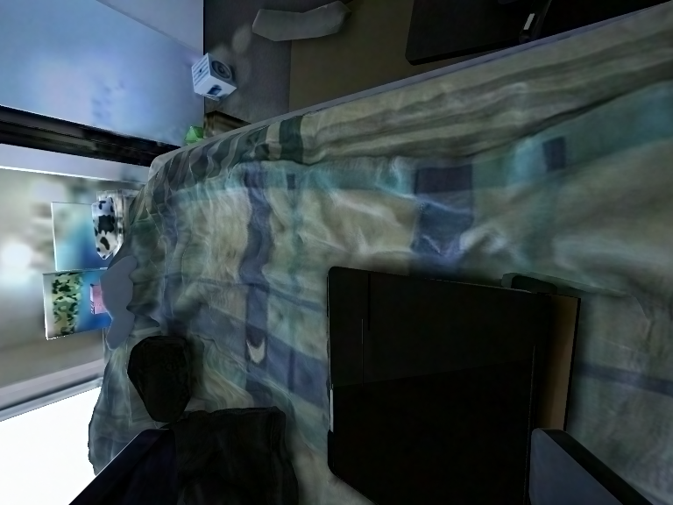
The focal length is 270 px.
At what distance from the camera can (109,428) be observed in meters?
0.70

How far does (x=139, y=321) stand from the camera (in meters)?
0.71

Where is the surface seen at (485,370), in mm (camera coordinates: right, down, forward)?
(137, 109, 247)

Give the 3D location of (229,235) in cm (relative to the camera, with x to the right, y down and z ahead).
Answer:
(-19.6, -3.1, 49.0)

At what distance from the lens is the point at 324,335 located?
0.37 m

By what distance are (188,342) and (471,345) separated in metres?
0.62

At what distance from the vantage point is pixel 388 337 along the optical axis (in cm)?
30.1

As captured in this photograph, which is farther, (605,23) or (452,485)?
(452,485)

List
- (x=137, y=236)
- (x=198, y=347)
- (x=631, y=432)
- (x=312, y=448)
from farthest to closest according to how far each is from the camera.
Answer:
(x=137, y=236) > (x=198, y=347) > (x=312, y=448) > (x=631, y=432)

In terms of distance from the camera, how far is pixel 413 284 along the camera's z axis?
0.902 ft

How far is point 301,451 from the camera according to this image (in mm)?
430

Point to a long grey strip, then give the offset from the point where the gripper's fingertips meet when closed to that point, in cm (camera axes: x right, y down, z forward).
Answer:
(318, 23), offset (-10.2, -129.6, 137.8)

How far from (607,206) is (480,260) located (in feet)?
0.29

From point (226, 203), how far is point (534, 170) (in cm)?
43.8

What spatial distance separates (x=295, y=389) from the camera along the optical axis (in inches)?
16.46

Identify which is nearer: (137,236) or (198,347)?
(198,347)

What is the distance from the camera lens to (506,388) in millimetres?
238

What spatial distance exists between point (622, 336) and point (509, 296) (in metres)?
0.07
